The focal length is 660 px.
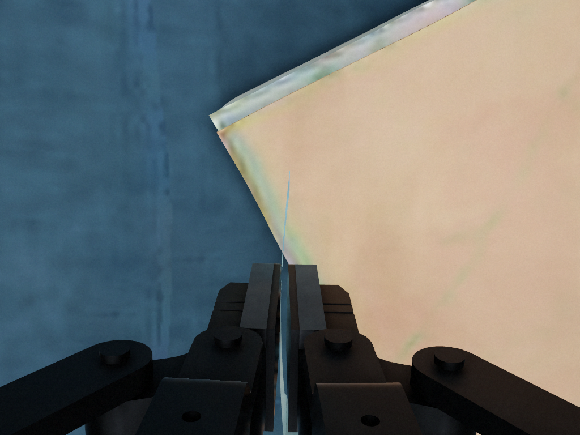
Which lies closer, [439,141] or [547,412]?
[547,412]

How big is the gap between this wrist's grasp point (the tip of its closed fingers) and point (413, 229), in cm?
6.6

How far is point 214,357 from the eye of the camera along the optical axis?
0.361ft

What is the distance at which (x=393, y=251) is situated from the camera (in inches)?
8.11

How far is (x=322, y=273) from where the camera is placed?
0.207 meters

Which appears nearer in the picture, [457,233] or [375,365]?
[375,365]

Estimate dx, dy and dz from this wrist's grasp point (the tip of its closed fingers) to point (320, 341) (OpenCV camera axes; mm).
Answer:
(7, -1, -38)

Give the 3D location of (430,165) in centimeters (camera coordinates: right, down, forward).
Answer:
(4.2, -1.5, 19.8)

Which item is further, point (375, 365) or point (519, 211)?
point (519, 211)

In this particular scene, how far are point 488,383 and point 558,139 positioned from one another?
116 mm

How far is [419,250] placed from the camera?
0.677ft

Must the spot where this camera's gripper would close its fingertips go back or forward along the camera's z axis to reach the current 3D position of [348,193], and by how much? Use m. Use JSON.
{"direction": "forward", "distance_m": 0.045}

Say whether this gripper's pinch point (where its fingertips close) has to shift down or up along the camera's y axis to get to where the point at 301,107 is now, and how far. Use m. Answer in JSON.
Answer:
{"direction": "up", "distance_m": 0.053}

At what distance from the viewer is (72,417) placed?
9.7 centimetres

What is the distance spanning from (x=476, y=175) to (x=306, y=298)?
8.8 cm

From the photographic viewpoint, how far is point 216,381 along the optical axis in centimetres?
9.4

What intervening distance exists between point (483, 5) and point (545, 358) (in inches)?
4.52

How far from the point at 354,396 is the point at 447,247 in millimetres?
124

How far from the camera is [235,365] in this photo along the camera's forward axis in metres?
0.108

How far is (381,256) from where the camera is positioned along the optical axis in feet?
0.676

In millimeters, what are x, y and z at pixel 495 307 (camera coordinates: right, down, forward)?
(66, 29, 213)

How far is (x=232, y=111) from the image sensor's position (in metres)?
0.188

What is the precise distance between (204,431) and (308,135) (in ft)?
0.397

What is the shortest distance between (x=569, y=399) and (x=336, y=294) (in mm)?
120

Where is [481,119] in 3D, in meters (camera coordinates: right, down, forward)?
(0.056, -0.029, 0.194)
